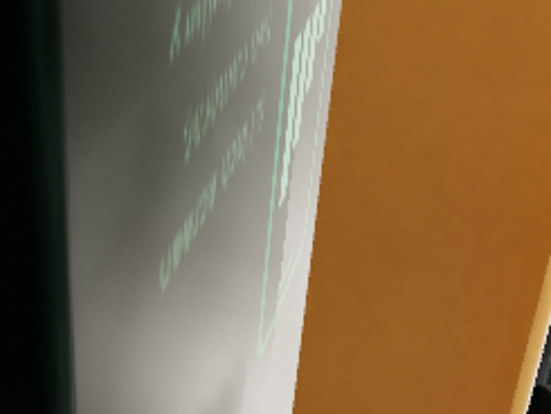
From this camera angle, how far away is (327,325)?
270 millimetres

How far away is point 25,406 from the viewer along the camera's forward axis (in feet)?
0.184

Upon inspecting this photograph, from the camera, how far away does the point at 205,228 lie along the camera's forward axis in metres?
0.083

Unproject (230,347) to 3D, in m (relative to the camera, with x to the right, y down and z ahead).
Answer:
(-0.005, 0.017, 0.108)

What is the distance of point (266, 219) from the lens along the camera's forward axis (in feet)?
0.379

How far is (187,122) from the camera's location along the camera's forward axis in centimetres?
7.0

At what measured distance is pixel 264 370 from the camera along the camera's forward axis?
0.463ft

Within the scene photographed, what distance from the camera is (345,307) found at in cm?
26.6

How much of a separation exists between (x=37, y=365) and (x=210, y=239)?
0.109 ft

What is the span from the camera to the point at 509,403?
25.9 centimetres

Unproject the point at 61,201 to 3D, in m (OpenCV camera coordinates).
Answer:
(-0.012, 0.000, 0.049)

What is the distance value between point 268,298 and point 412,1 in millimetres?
125

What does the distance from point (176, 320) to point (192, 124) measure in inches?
0.73

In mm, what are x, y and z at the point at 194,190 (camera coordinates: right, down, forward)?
(-7, -1, 76)

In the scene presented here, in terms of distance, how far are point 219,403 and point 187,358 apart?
2.3 centimetres

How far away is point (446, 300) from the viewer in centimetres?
25.5

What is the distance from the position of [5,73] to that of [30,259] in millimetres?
12
